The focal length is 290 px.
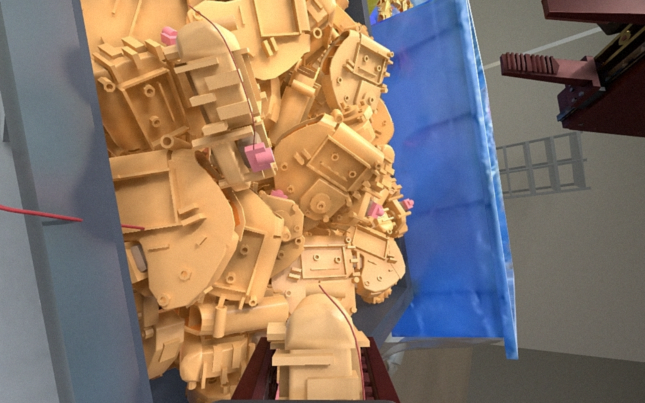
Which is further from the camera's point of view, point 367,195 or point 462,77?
point 462,77

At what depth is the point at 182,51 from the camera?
10.8cm

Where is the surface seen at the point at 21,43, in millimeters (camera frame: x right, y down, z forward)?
(-102, -54, 97)

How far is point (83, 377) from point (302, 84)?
198 mm

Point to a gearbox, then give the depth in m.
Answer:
[316,169], 0.216 m

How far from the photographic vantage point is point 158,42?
17.7 centimetres

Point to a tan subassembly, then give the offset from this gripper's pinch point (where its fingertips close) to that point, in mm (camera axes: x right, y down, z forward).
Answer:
[312,373], offset (-1, -16, -31)

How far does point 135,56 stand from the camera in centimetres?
13.9

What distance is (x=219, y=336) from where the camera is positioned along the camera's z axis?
0.568ft

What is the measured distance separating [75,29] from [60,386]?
0.134 meters

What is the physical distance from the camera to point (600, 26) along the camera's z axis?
9.93 inches

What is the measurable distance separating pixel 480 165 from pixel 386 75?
0.180m

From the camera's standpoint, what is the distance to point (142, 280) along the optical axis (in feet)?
0.505

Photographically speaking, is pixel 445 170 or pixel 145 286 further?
pixel 445 170

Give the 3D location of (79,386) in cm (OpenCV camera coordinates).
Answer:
(-8.4, 6.4, 9.9)

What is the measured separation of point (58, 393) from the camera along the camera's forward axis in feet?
0.345

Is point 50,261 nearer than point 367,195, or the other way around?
point 50,261

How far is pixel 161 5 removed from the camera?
0.571ft

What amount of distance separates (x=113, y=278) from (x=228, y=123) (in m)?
0.077
